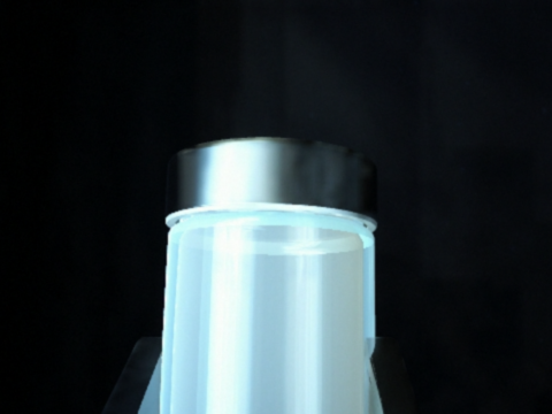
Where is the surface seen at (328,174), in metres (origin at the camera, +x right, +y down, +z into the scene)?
(0.010, -0.006, 0.121)

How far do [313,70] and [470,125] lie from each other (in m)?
0.06

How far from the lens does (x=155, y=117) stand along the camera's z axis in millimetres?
224

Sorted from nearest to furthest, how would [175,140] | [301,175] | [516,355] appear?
[301,175], [516,355], [175,140]

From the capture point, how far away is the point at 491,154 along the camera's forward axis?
0.22 meters

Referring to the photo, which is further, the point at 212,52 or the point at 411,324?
the point at 212,52

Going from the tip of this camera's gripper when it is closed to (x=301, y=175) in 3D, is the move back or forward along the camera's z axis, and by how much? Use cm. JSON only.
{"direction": "back", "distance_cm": 2.2}

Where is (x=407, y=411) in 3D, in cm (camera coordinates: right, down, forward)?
(2.2, 3.3, 10.7)

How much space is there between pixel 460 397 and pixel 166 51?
0.15 meters

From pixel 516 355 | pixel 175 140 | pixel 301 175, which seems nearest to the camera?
pixel 301 175

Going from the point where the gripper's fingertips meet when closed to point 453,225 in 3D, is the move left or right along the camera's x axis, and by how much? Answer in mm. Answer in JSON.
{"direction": "right", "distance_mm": 59}

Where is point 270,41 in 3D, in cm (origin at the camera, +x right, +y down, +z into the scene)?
(-0.2, -5.8, 22.9)

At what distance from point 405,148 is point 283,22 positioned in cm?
6.2

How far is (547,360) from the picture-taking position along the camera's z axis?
200 millimetres

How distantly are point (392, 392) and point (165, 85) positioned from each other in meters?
0.15

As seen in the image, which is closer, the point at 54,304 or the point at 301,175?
the point at 301,175

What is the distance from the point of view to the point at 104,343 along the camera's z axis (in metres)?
0.21

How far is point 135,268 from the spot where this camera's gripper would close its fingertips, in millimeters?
85

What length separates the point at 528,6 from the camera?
0.23 m

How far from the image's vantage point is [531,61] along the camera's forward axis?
22.4 cm

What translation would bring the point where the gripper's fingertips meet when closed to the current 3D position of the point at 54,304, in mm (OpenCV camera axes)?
(-69, -5, 70)

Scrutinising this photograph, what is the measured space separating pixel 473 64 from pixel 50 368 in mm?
171

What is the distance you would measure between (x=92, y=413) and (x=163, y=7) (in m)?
0.14

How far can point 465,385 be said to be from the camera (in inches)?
7.85

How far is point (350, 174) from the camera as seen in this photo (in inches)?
4.87

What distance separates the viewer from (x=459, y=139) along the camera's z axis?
0.22 metres
